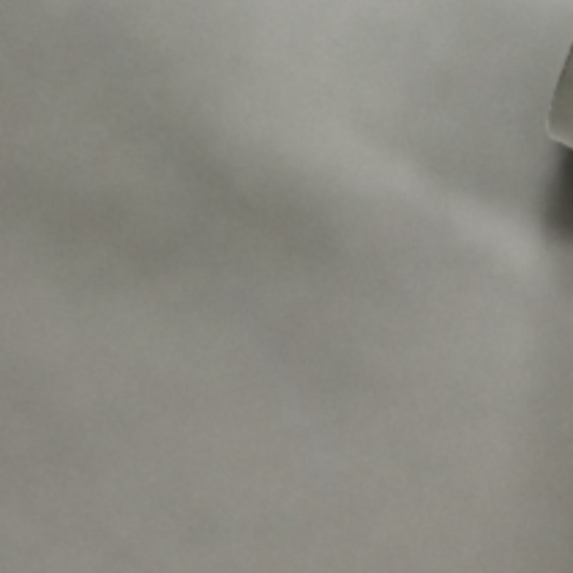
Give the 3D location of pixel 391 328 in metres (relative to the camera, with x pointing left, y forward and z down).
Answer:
(-0.024, 0.795, 0.010)

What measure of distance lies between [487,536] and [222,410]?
65mm

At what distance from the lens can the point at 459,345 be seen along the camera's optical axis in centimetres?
79.5

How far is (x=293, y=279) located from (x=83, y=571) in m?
0.101

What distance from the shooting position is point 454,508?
76.1 centimetres

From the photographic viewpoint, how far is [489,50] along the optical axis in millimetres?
866

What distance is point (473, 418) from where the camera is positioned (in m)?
0.780

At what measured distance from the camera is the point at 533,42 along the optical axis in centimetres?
87.0

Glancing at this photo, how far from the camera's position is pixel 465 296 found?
0.806m

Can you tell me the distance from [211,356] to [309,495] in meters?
0.044

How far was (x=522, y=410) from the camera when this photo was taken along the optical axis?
2.571 ft

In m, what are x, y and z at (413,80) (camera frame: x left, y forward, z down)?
(-0.031, 0.854, -0.051)

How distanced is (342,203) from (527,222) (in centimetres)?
4.5

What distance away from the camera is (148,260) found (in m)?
0.799

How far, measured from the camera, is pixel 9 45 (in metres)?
0.842

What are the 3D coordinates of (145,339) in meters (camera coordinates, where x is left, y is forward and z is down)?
(0.032, 0.782, 0.012)
